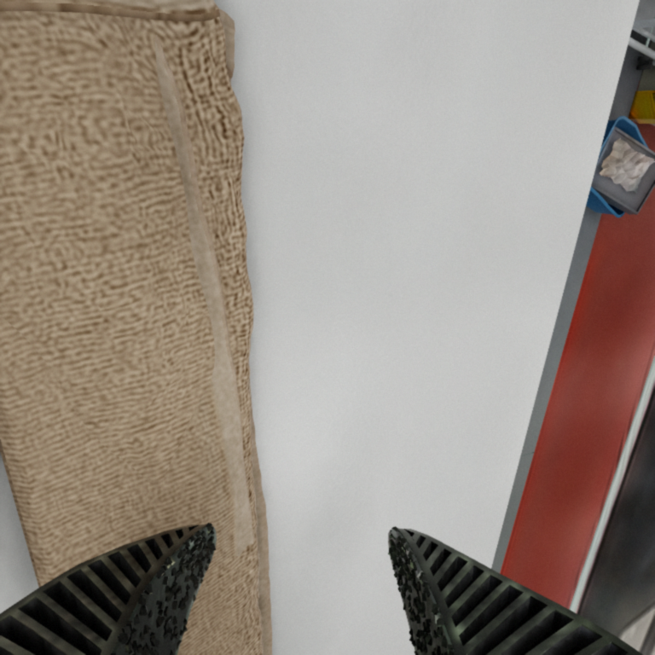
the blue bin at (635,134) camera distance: 62.1 inches.
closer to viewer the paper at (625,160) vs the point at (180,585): The point at (180,585).
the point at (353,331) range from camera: 9.4 inches.
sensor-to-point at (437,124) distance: 9.0 inches.
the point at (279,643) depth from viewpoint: 10.9 inches.
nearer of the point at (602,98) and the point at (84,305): The point at (84,305).
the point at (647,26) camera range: 50.8 inches.
